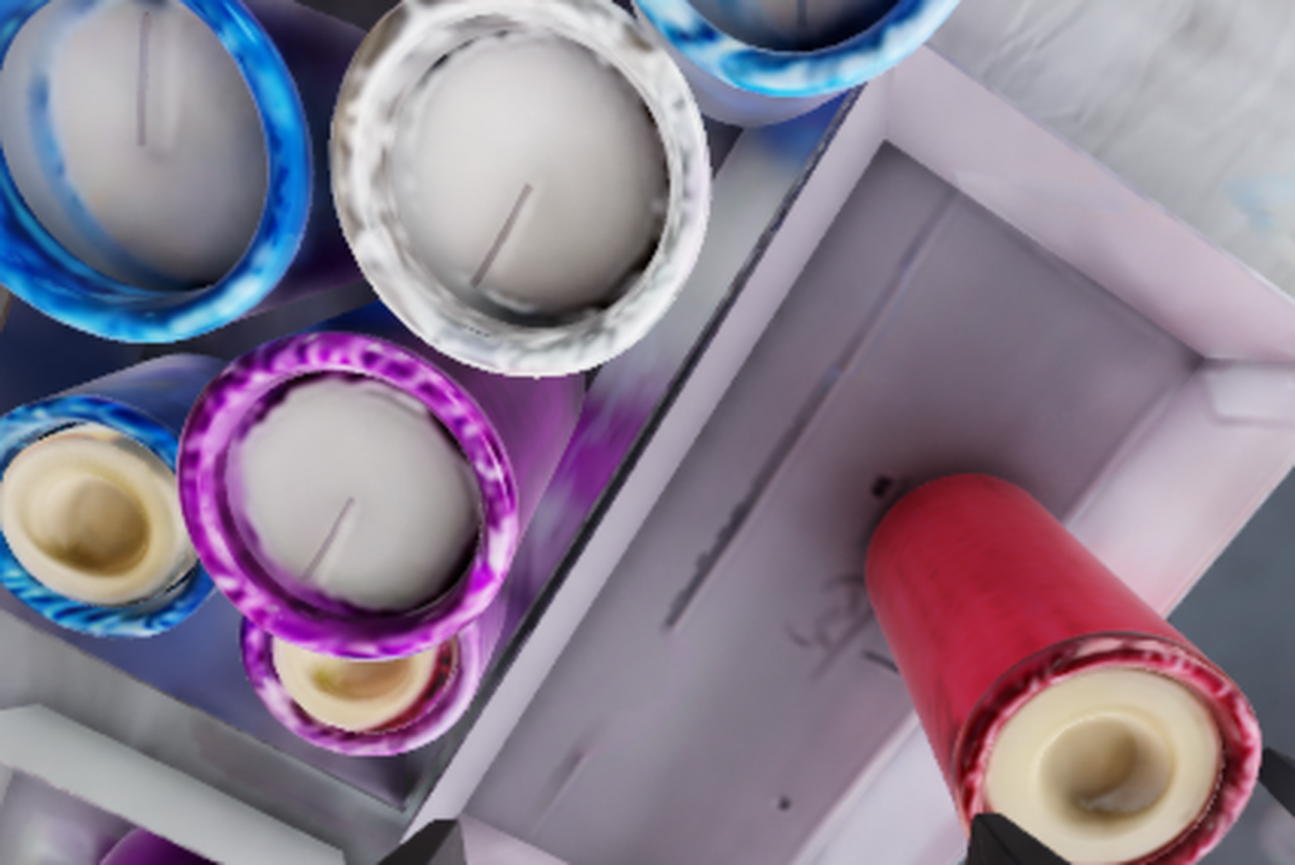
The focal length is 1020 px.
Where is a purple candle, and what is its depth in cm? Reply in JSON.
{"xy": [362, 478], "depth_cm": 15.7}
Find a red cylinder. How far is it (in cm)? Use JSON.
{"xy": [984, 626], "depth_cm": 18.9}
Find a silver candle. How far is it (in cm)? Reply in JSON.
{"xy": [462, 132], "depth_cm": 14.6}
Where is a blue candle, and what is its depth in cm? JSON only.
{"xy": [213, 98], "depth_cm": 14.3}
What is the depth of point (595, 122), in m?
0.14
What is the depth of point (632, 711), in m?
0.29
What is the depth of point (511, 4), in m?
0.13
